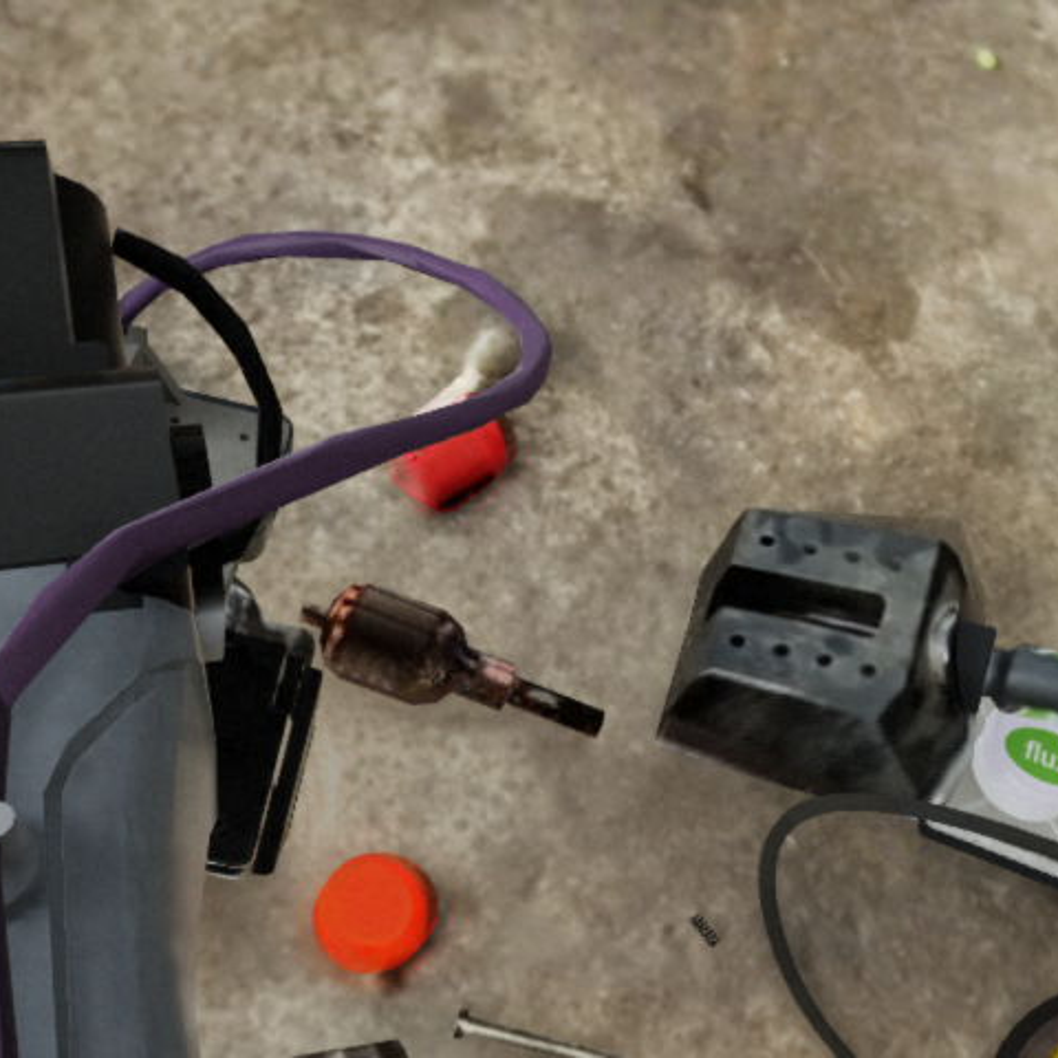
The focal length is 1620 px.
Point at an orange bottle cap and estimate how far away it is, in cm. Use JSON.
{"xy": [393, 909], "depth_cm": 51.3}
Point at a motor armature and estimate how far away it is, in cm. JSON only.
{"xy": [413, 651], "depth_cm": 54.4}
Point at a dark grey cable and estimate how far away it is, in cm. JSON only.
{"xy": [776, 832], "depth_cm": 50.0}
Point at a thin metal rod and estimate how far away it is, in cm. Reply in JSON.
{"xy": [574, 1050], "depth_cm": 51.2}
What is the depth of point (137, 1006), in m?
0.189
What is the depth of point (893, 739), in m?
0.541
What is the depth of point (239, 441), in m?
0.453
